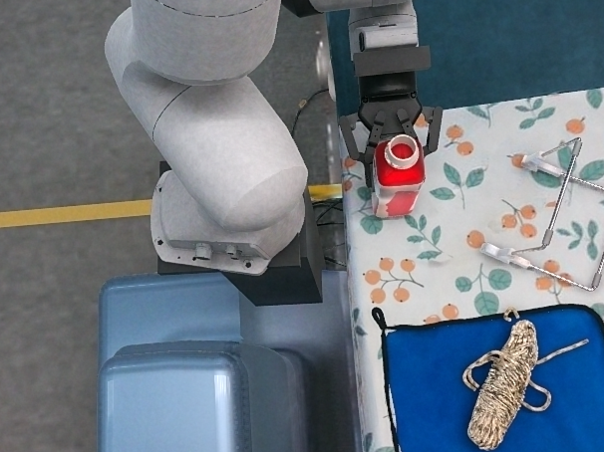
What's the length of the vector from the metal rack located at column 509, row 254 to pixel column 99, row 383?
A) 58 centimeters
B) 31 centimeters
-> A
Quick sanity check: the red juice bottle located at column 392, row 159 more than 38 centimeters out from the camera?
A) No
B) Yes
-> B
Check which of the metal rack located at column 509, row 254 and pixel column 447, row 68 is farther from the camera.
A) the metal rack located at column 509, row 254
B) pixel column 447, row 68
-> B
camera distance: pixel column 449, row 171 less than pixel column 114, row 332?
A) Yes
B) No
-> A
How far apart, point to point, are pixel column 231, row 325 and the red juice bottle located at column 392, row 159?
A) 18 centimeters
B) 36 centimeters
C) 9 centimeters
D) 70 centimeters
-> D
